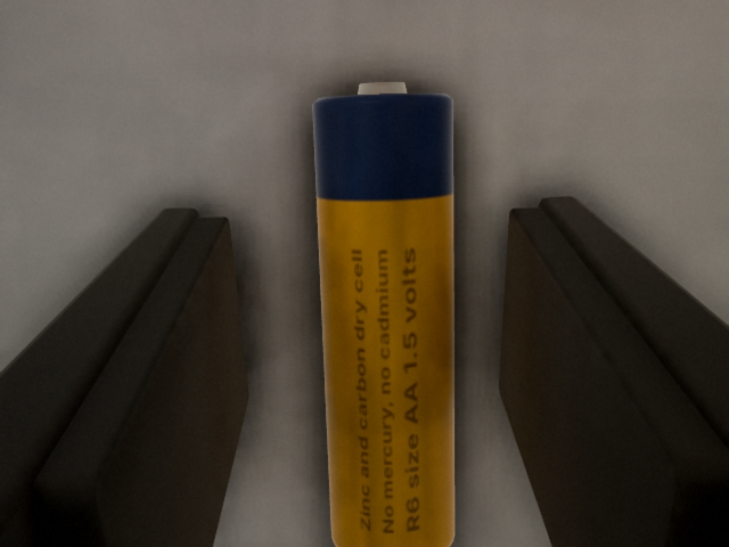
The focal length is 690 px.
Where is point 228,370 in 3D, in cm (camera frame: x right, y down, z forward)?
(-1.3, 1.0, 6.8)

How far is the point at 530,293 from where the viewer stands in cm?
6.3

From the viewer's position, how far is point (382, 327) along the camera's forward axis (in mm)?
67

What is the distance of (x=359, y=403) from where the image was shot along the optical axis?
0.07 metres

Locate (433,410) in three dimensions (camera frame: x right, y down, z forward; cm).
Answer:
(0.7, 1.4, 7.0)

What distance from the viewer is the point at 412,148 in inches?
2.51

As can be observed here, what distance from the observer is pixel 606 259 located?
0.181ft

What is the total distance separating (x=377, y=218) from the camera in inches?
2.54

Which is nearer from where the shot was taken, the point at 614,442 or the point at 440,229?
the point at 614,442

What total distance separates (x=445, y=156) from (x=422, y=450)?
0.097 feet

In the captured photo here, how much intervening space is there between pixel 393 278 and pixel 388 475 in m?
0.02

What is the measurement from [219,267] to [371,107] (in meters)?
0.02

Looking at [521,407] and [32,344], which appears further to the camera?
[521,407]

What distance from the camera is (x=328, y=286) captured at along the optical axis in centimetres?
6.9

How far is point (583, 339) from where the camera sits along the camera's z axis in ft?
0.16

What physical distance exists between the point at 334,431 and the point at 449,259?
22mm

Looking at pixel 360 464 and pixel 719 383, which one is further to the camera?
pixel 360 464
